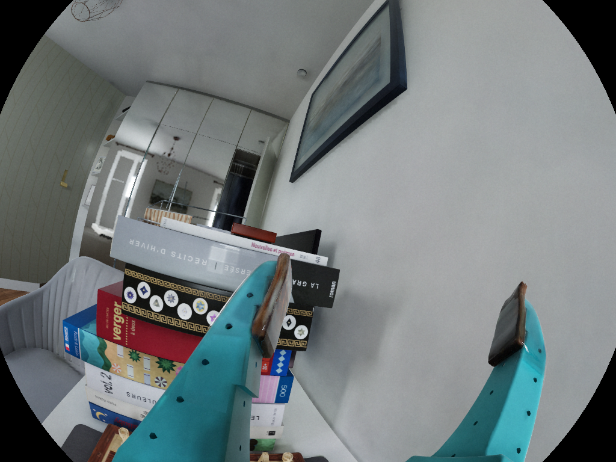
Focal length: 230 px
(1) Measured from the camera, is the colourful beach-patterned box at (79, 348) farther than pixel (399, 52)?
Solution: no
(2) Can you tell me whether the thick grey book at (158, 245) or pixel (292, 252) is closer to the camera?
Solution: the thick grey book at (158, 245)
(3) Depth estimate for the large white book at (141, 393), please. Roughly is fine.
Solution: around 0.19 m
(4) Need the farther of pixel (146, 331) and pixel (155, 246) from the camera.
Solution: pixel (146, 331)
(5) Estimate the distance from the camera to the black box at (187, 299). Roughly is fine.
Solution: around 0.18 m
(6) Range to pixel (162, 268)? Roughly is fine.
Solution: around 0.18 m
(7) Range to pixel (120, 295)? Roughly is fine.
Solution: around 0.20 m
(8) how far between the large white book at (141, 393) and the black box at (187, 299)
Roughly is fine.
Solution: around 0.19 m
